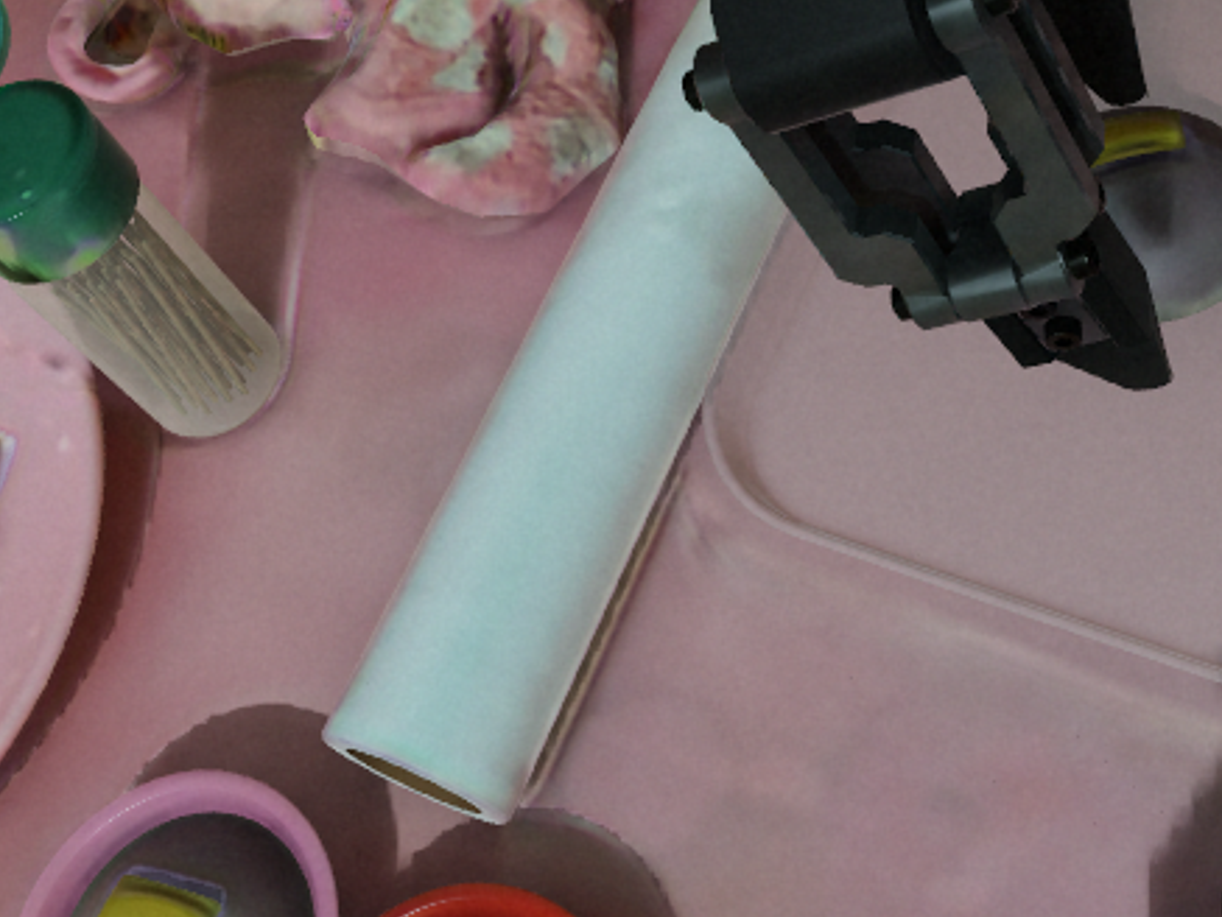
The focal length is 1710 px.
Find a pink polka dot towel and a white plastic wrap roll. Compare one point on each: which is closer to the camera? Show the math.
Pink polka dot towel: at (454, 51), depth: about 48.6 cm
White plastic wrap roll: at (574, 462), depth: about 39.1 cm
Comparison: 39.1 < 48.6
Answer: white plastic wrap roll
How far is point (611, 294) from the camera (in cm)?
40.8
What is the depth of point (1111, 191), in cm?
39.8
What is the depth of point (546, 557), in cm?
38.3
